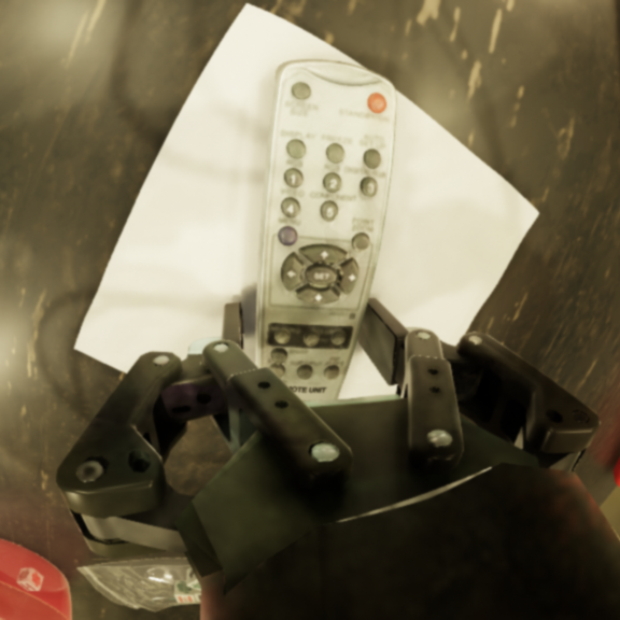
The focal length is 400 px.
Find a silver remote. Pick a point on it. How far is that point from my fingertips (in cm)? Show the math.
Where the fingertips would meet: pixel (300, 317), depth: about 17.3 cm
Silver remote: pixel (349, 168), depth: about 13.2 cm
Forward = object depth - fingertip depth = 13.2 - 17.3 = -4.1 cm
Right of the fingertips: about 1.3 cm
Down from the fingertips: about -5.4 cm
Distance = sqrt(forward^2 + right^2 + down^2) = sqrt((-4.1)^2 + 1.3^2 + (-5.4)^2) = 6.9 cm
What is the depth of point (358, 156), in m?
0.131
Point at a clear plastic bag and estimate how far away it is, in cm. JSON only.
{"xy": [118, 582], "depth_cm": 24.5}
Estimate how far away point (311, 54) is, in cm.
12.9
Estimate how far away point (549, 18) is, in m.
0.119
